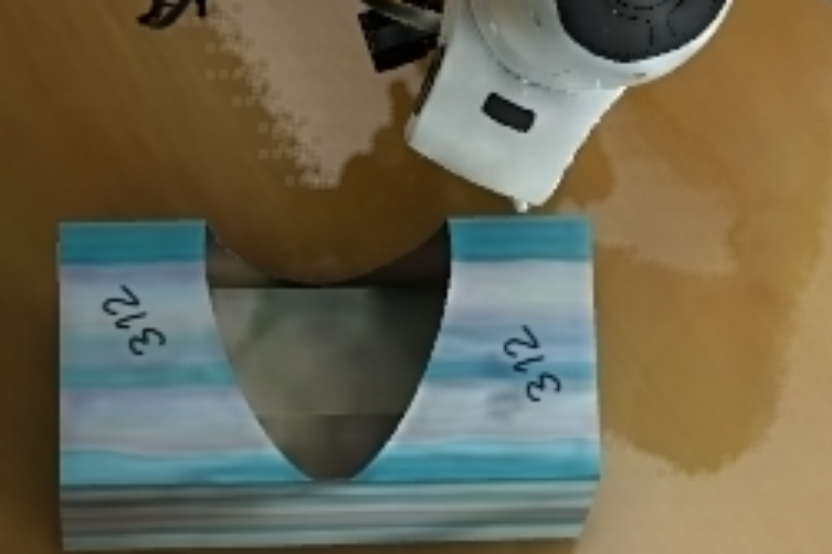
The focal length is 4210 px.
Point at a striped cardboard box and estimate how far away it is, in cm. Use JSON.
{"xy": [124, 326], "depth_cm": 176.6}
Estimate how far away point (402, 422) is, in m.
1.770
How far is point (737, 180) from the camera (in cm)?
193.7
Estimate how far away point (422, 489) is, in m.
1.776
